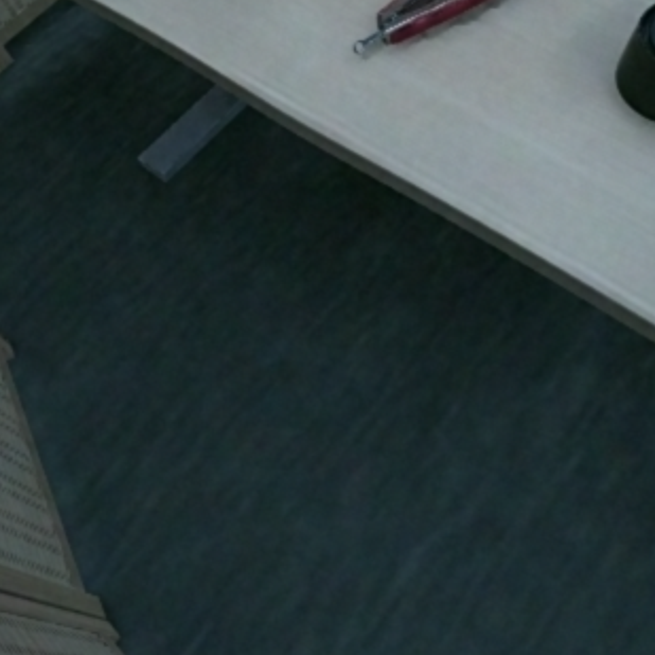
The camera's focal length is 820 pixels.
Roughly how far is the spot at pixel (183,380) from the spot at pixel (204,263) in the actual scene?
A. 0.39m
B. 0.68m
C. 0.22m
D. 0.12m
C
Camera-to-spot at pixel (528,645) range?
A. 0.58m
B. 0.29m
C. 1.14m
C
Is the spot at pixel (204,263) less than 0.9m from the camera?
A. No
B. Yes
A
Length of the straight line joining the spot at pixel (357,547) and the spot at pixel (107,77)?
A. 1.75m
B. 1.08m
B
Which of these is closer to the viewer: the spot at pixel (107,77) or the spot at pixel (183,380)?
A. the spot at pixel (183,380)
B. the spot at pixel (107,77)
A
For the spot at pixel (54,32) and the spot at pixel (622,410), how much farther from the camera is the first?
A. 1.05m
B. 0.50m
B
